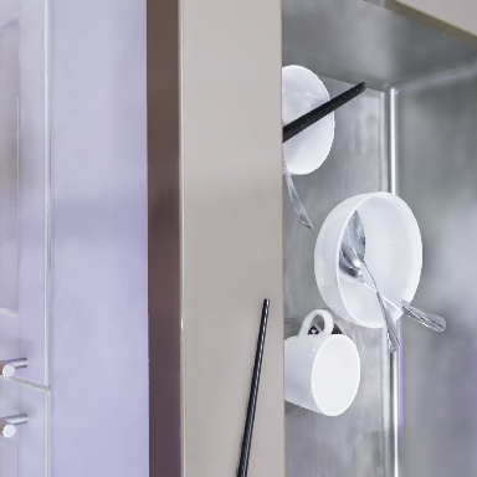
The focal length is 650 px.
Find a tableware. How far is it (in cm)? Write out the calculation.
Location: (352, 249)
Edges: (368, 193), (368, 327)
Apparent size = 327 - 193 = 134 px
True size ~ 16.2 cm
Depth = focal length * true size / apparent size = 650 * 16.2 / 134 = 78.6 cm
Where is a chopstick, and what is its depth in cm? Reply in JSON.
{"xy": [334, 99], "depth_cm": 69.0}
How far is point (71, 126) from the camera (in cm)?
55.5
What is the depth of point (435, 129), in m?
0.860
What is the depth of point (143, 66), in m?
0.477
